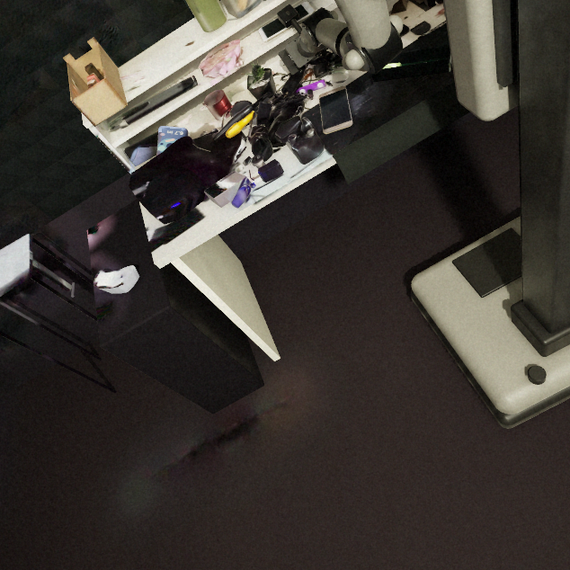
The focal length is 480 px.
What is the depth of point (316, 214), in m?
2.032
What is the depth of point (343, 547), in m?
1.331
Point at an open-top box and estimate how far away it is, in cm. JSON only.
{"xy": [101, 100], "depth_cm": 115.6}
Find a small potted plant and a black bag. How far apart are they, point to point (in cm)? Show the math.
Small potted plant: at (255, 86), depth ≈ 128.8 cm
Black bag: at (193, 167), depth ≈ 120.2 cm
Gap across the image ≈ 27.6 cm
Depth gap = 128.8 - 120.2 = 8.6 cm
Straight-line distance = sqrt(gap across the image^2 + depth gap^2) = sqrt(27.6^2 + 8.6^2) = 28.9 cm
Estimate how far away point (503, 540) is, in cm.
119.9
